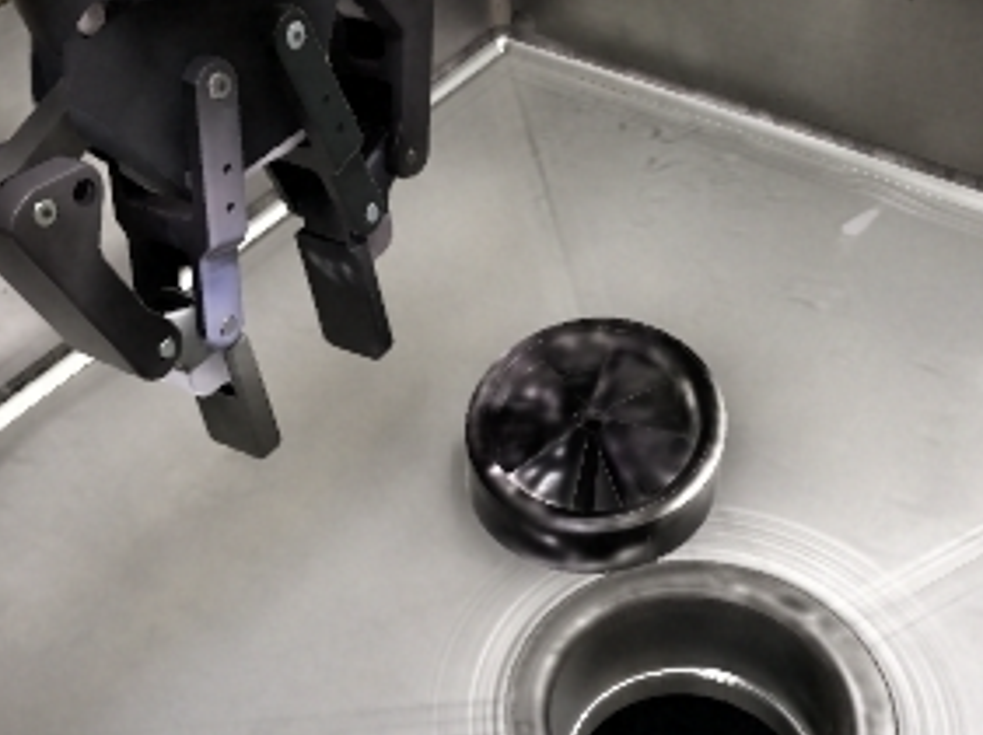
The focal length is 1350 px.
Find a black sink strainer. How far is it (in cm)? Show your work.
Position in the image: (627, 481)
Opposite edges: (466, 446), (724, 446)
Span in the image = 724 − 466 = 258 px
Physical span ≈ 8.3 cm
Distance from the camera = focal length × physical span / span in the image = 1350 × 8.3 / 258 = 43.4 cm
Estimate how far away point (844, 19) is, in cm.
52.2
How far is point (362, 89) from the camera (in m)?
0.358
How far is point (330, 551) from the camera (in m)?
0.449
